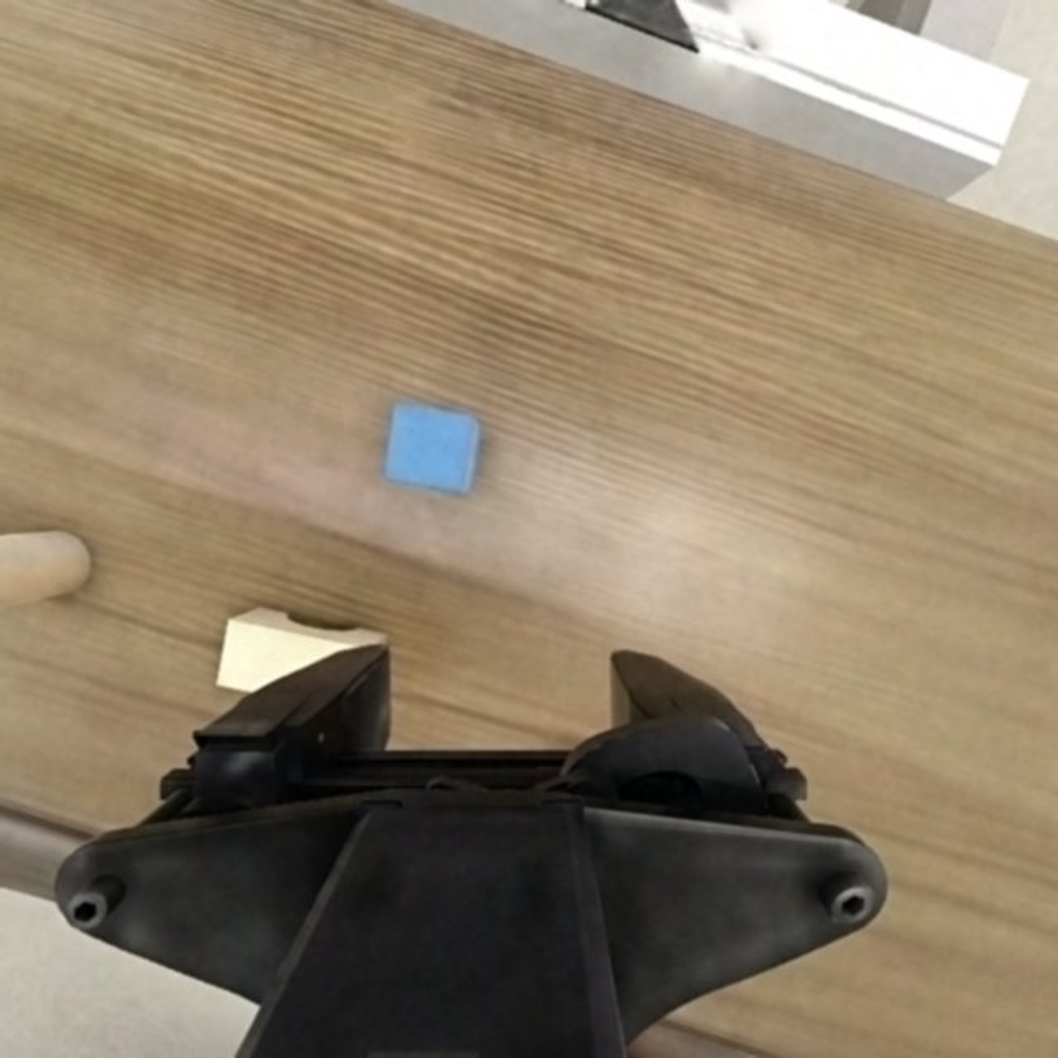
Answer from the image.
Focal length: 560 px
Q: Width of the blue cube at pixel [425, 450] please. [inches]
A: 1.2 inches.
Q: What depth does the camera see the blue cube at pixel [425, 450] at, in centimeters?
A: 20.0 centimeters.
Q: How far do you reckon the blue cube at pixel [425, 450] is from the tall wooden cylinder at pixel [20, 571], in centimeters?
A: 17.3 centimeters.
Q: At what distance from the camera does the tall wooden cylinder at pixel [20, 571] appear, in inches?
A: 8.7 inches.
